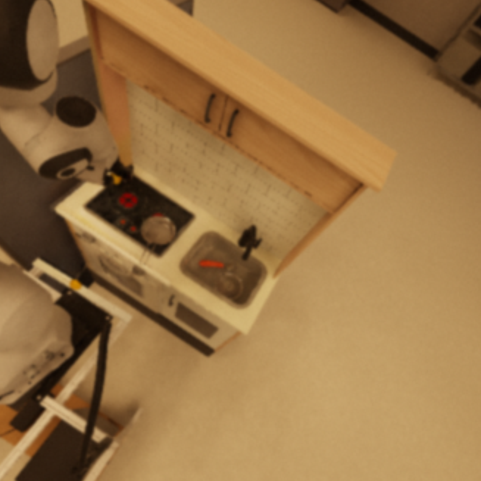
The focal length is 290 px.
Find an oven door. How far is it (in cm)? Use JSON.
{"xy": [112, 266], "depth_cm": 95.9}
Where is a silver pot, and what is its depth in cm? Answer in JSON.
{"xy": [164, 228], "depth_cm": 89.7}
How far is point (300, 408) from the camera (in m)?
1.452
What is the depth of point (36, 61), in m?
0.264
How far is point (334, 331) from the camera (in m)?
1.680
